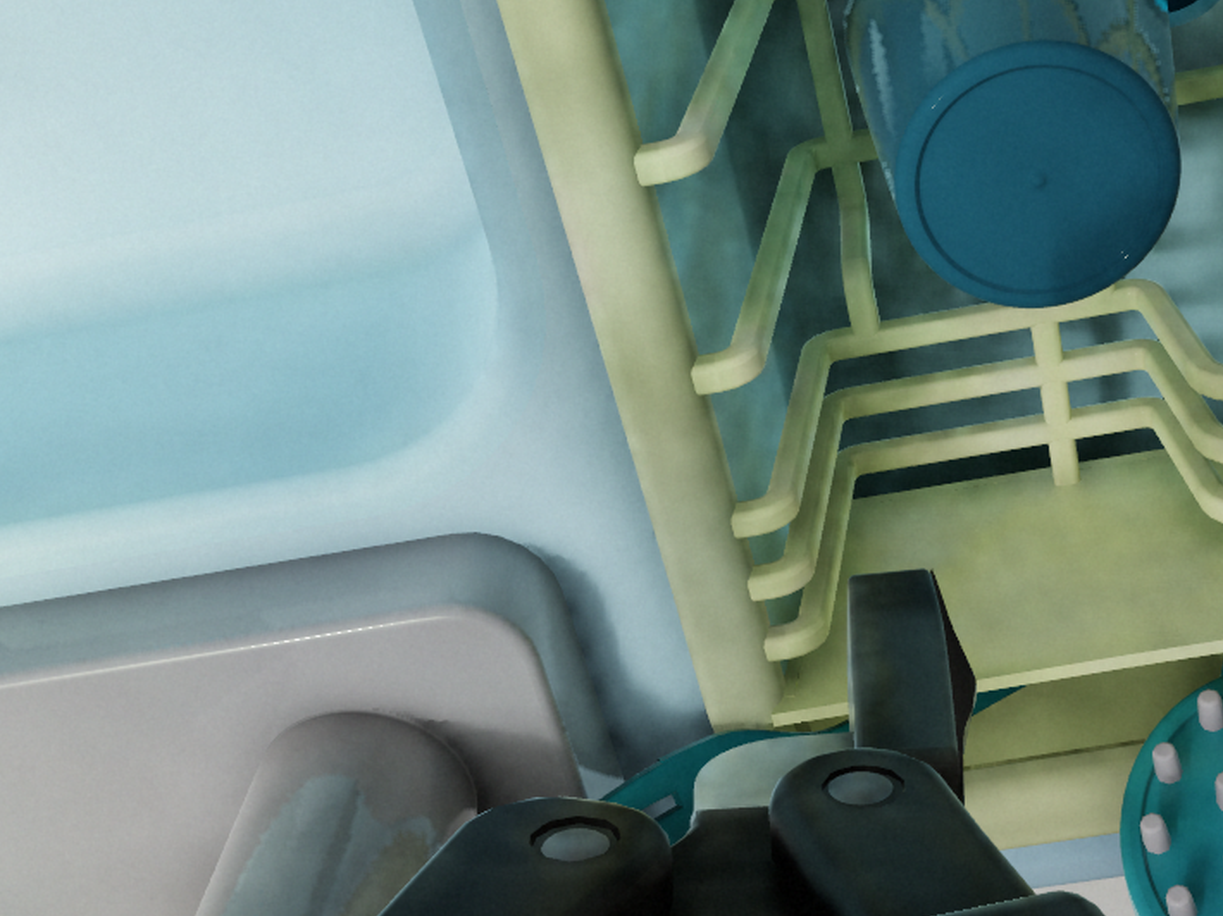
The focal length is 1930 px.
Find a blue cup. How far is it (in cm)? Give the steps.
Location: (1056, 179)
Opposite edges: (863, 108), (1172, 57)
Size in pixels = sqrt((1172 - 863)**2 + (108 - 57)**2) = 313 px
Real size ~ 3.5 cm
Depth = focal length * real size / size in pixels = 1930 * 3.5 / 313 = 21.6 cm
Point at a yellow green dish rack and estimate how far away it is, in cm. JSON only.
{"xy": [1070, 553], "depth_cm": 24.8}
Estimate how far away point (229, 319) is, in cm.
26.0
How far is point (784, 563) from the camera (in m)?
0.224
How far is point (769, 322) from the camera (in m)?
0.217
